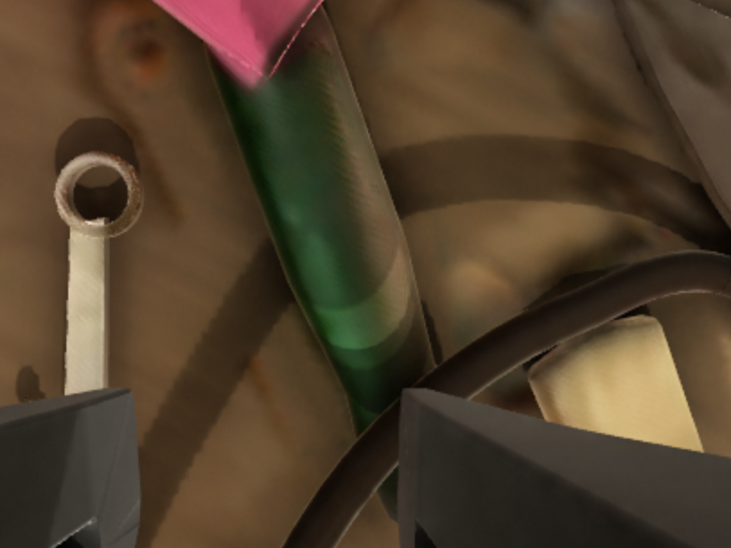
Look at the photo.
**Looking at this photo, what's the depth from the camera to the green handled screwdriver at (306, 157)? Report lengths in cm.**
12 cm

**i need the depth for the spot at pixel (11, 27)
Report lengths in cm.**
14 cm

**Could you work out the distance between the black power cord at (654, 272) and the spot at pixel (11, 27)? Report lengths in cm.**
11 cm

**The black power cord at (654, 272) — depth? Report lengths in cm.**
13 cm

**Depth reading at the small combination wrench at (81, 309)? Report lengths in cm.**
13 cm

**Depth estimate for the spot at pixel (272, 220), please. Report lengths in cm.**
13 cm

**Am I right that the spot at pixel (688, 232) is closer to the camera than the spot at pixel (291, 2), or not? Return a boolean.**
false

